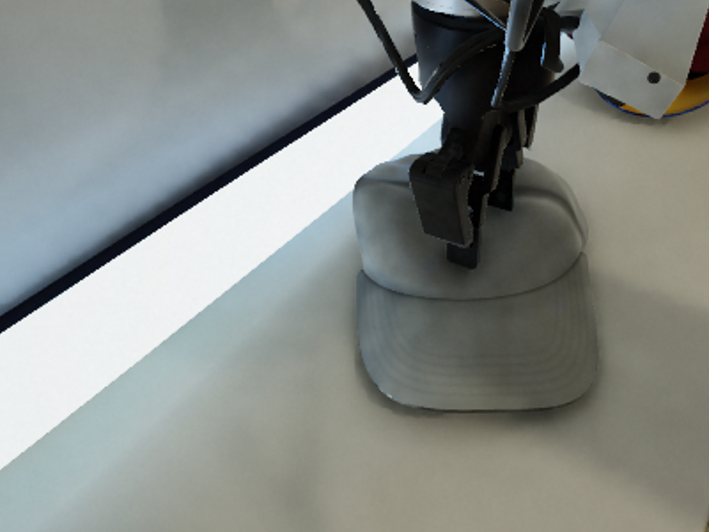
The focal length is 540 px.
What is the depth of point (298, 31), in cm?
46.6
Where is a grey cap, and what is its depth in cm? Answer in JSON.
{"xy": [529, 327], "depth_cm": 35.2}
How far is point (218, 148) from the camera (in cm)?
44.7
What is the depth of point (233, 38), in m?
0.42
